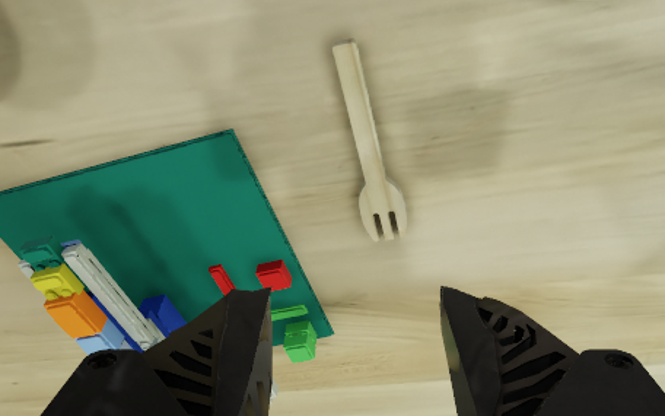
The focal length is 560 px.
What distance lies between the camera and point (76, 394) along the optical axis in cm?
12.4

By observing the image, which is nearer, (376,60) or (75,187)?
(376,60)

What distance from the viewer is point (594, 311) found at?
1.131 feet

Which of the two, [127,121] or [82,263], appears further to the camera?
[127,121]

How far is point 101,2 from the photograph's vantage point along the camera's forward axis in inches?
9.81

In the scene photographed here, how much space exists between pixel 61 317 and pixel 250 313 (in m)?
0.143

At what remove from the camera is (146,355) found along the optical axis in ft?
0.484

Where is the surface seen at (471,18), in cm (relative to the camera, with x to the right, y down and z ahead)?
(6.0, -8.0, 24.2)

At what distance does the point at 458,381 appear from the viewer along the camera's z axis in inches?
5.70

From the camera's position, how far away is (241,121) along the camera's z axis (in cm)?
27.9

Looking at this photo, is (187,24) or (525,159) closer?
(187,24)

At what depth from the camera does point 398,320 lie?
360 millimetres

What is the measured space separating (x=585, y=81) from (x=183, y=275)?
24.3 cm

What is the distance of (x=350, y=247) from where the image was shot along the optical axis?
1.064ft

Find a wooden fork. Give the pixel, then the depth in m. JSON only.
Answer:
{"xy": [381, 186], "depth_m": 0.290}

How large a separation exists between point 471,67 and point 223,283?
18.6 centimetres

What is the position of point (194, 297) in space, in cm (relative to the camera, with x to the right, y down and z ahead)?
(-8.6, 5.6, 35.2)

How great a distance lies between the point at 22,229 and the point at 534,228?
0.289 meters
